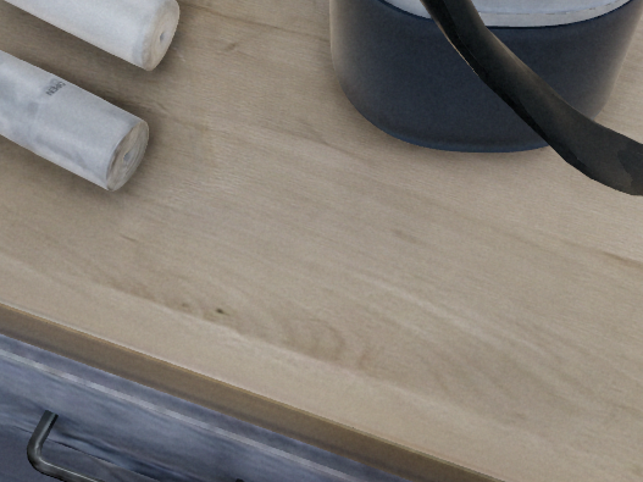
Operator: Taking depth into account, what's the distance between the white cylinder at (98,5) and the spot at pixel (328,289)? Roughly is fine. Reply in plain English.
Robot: As the crow flies, the white cylinder at (98,5) to the spot at pixel (328,289) is 16 cm.
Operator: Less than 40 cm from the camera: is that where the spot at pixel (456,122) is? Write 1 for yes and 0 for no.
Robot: 0
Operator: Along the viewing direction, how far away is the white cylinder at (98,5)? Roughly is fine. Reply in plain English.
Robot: The distance from the camera to the white cylinder at (98,5) is 57 cm.
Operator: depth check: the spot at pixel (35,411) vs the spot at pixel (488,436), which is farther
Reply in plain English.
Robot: For the spot at pixel (35,411) versus the spot at pixel (488,436), the deeper object is the spot at pixel (35,411).
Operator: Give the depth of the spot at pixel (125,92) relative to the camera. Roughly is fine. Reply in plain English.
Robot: The spot at pixel (125,92) has a depth from the camera of 59 cm.
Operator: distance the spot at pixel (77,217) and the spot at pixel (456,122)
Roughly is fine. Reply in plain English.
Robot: From the spot at pixel (77,217) to the spot at pixel (456,122) it is 17 cm.
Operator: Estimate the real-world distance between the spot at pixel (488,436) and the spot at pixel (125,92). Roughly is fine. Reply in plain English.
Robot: The spot at pixel (488,436) and the spot at pixel (125,92) are 22 cm apart.
